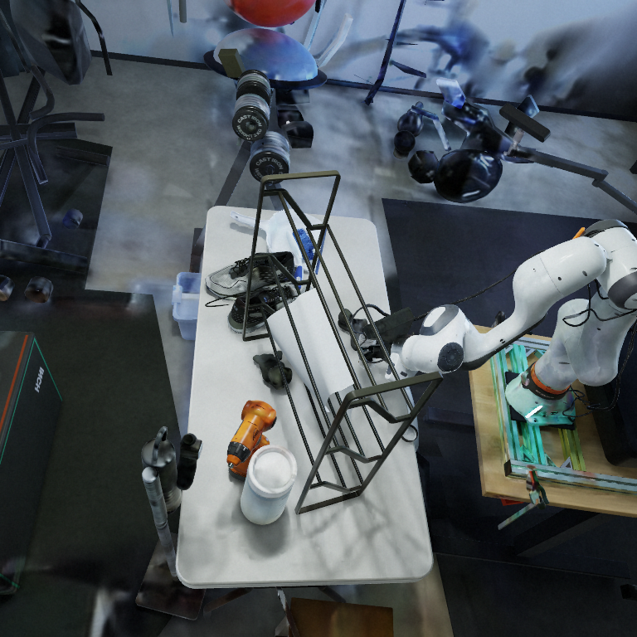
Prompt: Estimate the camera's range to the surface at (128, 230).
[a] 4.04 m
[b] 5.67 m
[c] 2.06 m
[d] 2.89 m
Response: d

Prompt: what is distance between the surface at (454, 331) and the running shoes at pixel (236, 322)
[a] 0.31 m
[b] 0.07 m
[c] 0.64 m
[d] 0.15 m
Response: c

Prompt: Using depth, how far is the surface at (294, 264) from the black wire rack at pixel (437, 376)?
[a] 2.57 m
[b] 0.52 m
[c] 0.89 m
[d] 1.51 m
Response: c

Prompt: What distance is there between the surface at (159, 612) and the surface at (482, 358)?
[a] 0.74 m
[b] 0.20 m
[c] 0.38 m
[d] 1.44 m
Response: d

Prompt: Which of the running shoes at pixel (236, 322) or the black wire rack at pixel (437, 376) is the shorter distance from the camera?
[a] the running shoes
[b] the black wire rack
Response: b

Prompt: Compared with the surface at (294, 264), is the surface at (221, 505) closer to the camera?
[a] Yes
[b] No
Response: a

